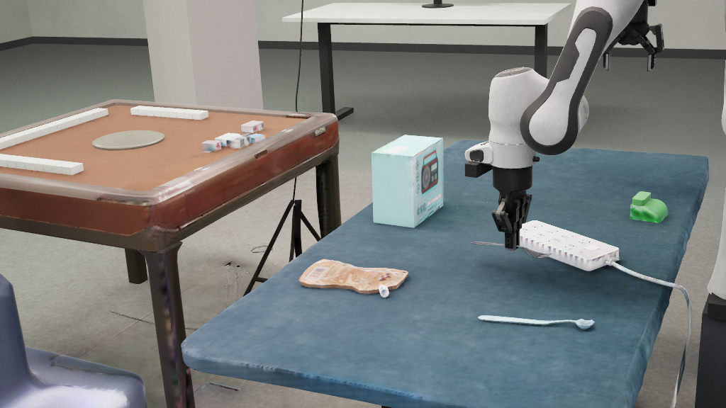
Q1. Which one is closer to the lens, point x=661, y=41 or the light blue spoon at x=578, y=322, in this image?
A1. light blue spoon at x=578, y=322

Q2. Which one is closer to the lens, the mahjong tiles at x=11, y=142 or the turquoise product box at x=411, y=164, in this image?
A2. turquoise product box

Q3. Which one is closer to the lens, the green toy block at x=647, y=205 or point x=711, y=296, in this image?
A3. point x=711, y=296

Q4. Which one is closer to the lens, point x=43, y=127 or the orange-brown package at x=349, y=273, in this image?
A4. orange-brown package at x=349, y=273

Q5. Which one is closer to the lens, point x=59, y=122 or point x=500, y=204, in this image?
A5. point x=500, y=204

